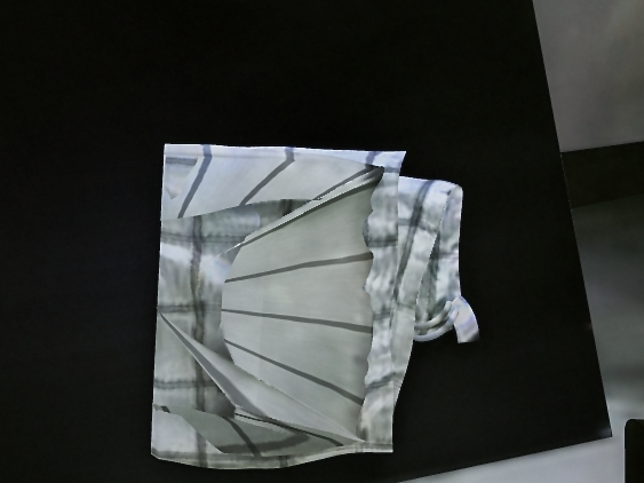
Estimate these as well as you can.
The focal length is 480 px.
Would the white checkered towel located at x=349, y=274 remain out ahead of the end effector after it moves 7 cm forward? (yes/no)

yes

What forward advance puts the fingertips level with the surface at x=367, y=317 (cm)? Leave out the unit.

14.8

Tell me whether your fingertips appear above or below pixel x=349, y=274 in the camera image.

below

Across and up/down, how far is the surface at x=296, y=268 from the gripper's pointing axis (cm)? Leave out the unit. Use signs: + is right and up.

(-1.7, 1.3)

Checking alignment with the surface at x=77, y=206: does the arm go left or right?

left

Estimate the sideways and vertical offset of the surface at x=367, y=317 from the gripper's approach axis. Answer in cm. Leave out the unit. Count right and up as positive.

(1.6, -1.0)

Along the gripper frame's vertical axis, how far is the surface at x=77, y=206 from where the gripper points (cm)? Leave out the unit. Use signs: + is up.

4.1

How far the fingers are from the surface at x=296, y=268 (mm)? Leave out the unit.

145

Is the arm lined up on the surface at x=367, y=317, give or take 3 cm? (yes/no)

yes

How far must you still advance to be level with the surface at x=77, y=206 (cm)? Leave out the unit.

15.0

